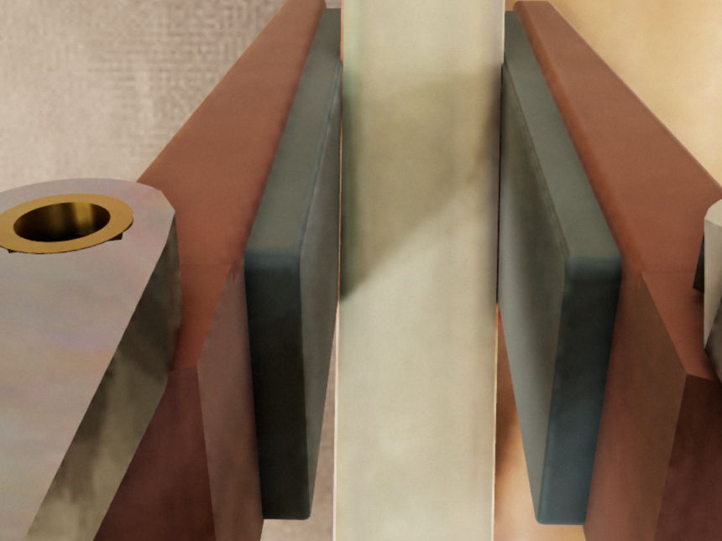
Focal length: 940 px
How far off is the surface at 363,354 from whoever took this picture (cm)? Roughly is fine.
~8 centimeters.
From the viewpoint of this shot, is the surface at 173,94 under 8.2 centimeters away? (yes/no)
No.
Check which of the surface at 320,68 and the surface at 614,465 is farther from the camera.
The surface at 320,68.
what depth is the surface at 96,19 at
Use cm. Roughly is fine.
~17 centimeters.
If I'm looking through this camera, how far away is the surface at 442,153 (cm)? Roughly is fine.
~8 centimeters.
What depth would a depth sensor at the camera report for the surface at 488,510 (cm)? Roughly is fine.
~8 centimeters.
